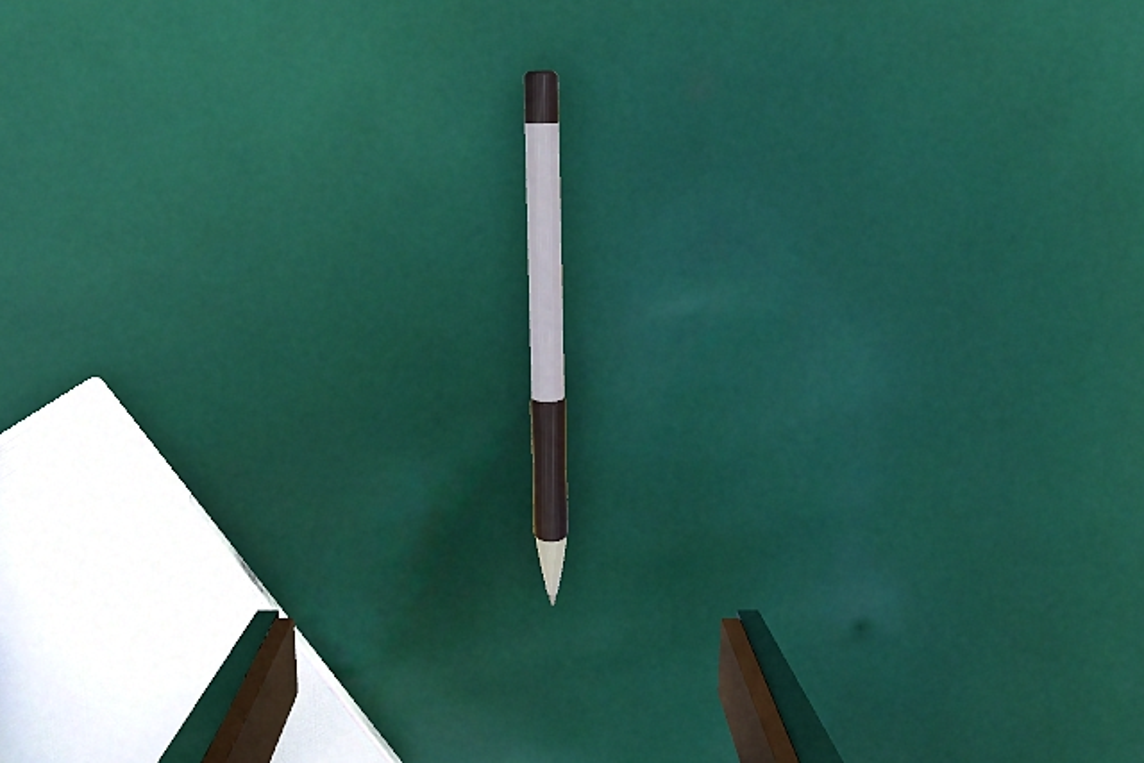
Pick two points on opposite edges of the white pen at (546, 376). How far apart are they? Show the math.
Actual size ≈ 13.7 cm
Endpoints: (540, 71), (552, 605)
Size in the image = √((552 - 540)² + (605 - 71)²) = 534 px
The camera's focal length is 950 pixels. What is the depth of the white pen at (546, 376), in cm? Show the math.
Distance = focal length × actual size / size in the image = 950 × 13.7 / 534 = 24.4 cm
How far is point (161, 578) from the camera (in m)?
0.253
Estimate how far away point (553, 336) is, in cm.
23.5
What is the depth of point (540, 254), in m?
0.230
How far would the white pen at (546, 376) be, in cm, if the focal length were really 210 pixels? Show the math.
Distance = focal length × actual size / size in the image = 210 × 13.7 / 534 = 5.4 cm
